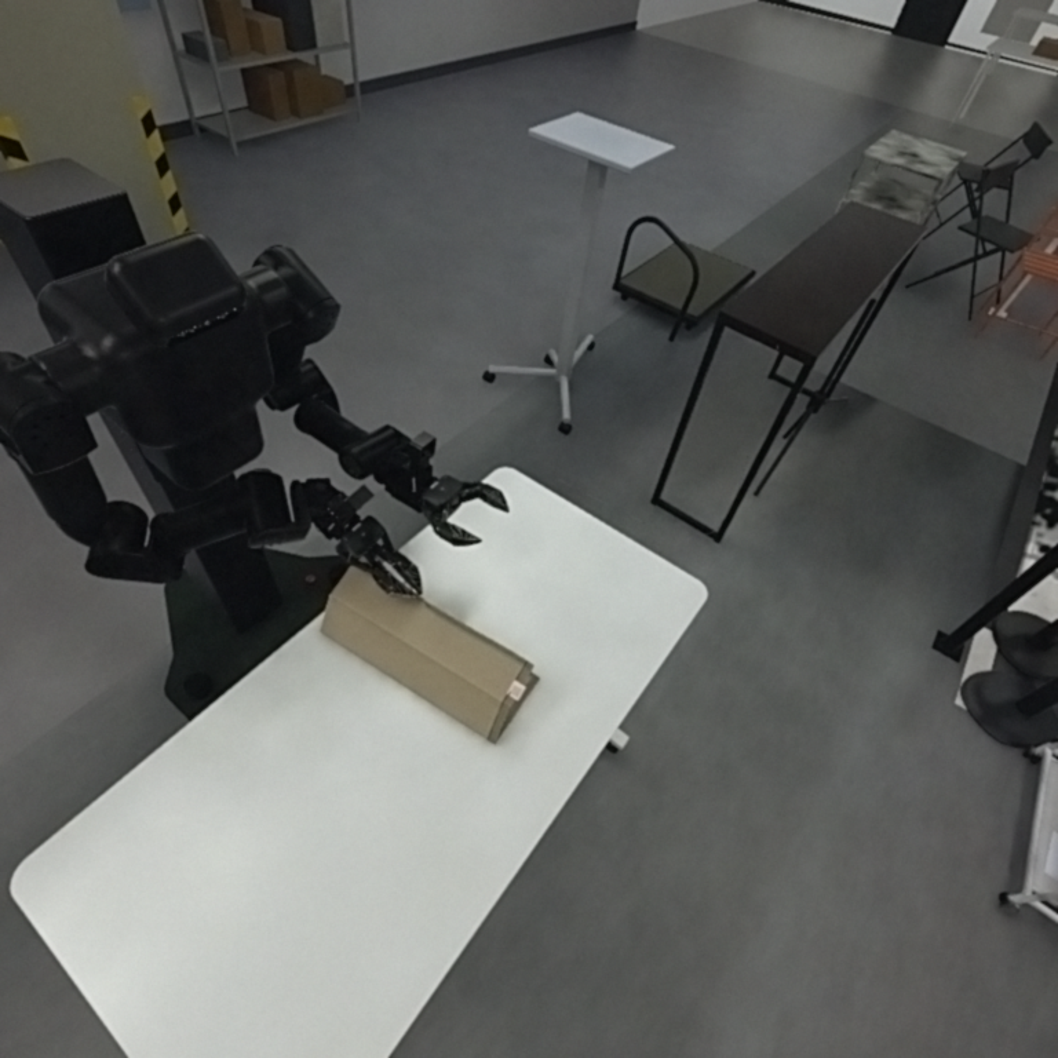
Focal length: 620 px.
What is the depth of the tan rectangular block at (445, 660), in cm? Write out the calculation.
Actual size ≈ 41.9 cm
Edge pixels: (335, 589), (519, 708)
Apparent size = √((519 − 335)² + (708 − 589)²) = 219 px
Distance = focal length × actual size / apparent size = 620 × 41.9 / 219 = 118.6 cm
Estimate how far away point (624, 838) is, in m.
1.779
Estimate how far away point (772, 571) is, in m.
2.476
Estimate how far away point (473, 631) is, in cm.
113.9
